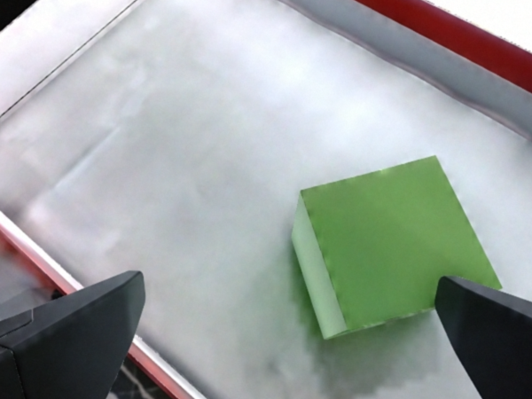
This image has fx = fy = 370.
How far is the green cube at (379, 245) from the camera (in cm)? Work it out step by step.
Real size ≈ 7.6 cm
Opposite edges: (301, 268), (468, 220)
Apparent size = √((468 − 301)² + (268 − 220)²) = 174 px
Distance = focal length × real size / apparent size = 370 × 7.6 / 174 = 16.2 cm
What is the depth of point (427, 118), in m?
0.231
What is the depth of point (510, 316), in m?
0.078
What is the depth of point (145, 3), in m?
0.276
